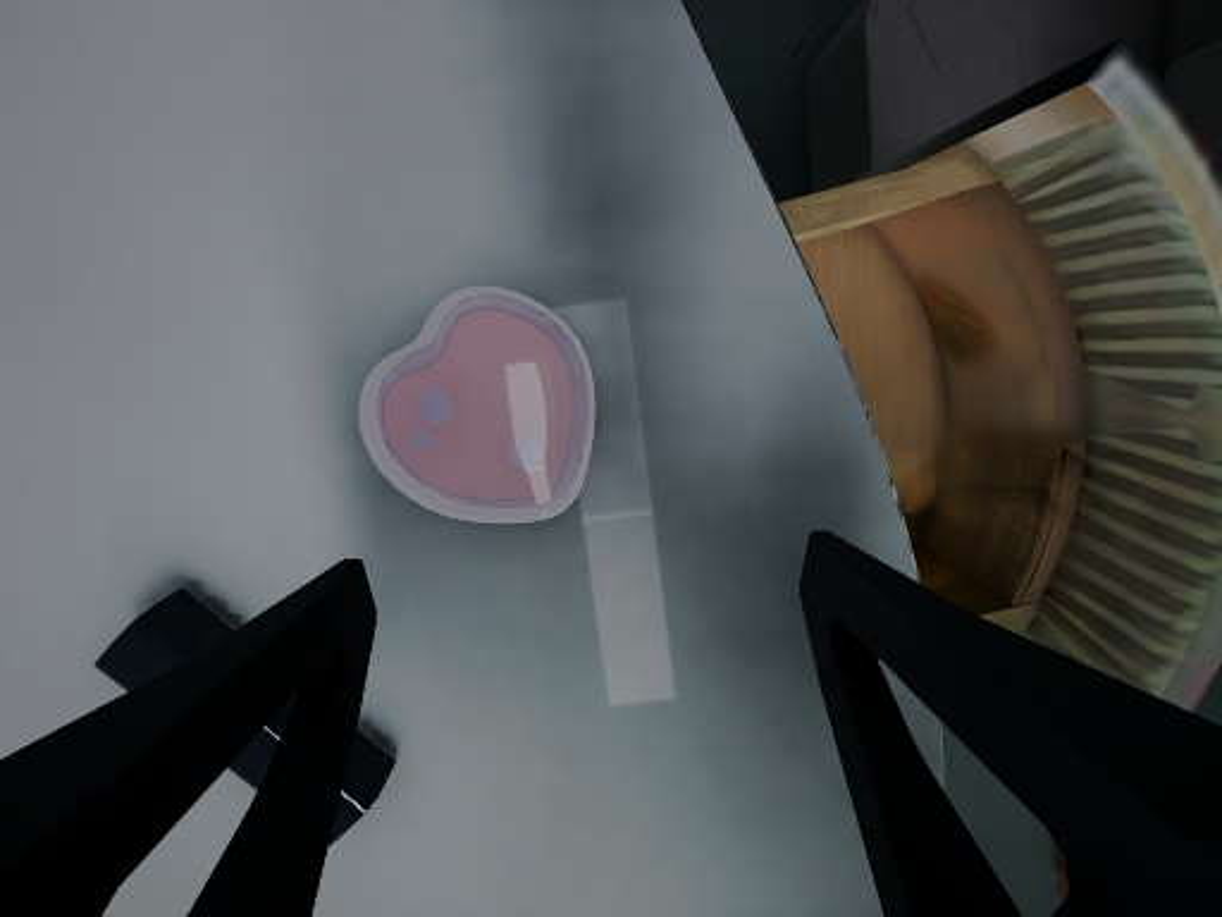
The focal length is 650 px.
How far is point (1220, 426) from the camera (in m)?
0.238
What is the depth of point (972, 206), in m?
0.283
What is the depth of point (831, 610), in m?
0.100
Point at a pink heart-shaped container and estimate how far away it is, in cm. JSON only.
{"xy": [454, 426], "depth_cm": 14.5}
